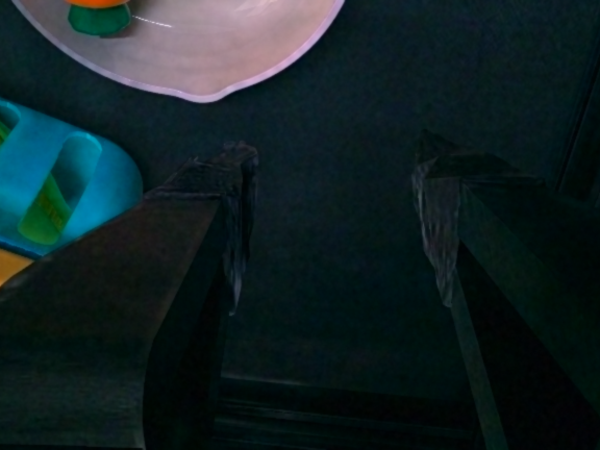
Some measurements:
1. Which is nearer in depth, pixel column 109, row 175 or pixel column 75, row 344?
The nearer one is pixel column 75, row 344.
2. checking depth order, pixel column 129, row 94 or pixel column 296, row 38 nearer the camera?
pixel column 296, row 38
3. If I drew a straight line from pixel column 75, row 344 to pixel column 129, row 94, how long would it be (mm)?
Roughly 252 mm.
4. Who's closer to the camera, pixel column 432, row 111 or pixel column 435, row 243?
Pixel column 435, row 243, by the look of it.
5. Estimate how far from the lens pixel column 402, row 109 is. (in mm)
It's roughly 312 mm from the lens.
